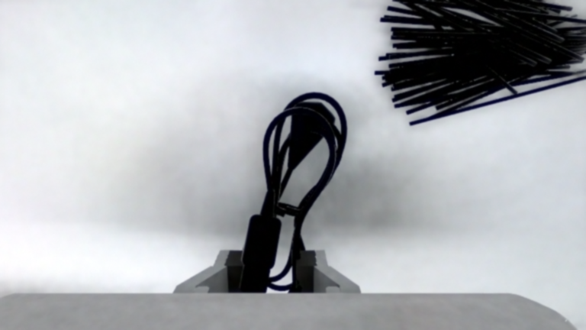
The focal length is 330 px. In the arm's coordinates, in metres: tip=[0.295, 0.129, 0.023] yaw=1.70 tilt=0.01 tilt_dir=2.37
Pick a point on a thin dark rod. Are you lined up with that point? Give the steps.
Thin dark rod: pixel (539, 89)
Spot straight below the gripper: (275, 237)
Offset right in the image ≈ 0.140 m
Offset up in the image ≈ 0.085 m
Image right, in the arm's axes = (cos(yaw), sin(yaw)) = (cos(1.70), sin(1.70)) = (-0.129, 0.992)
Image up, in the arm's axes = (-sin(yaw), cos(yaw)) = (-0.992, -0.129)
Move = offset right · image right + offset up · image up = 0.140 · (-0.129, 0.992) + 0.085 · (-0.992, -0.129) = (-0.102, 0.128) m
Target = tip + move = (0.295, 0.129) + (-0.102, 0.128) = (0.193, 0.257) m
Length of the move = √((-0.102)² + 0.128²) = 0.164 m
Lined up (within 0.02 m)? 0.164 ≥ 0.02, so no
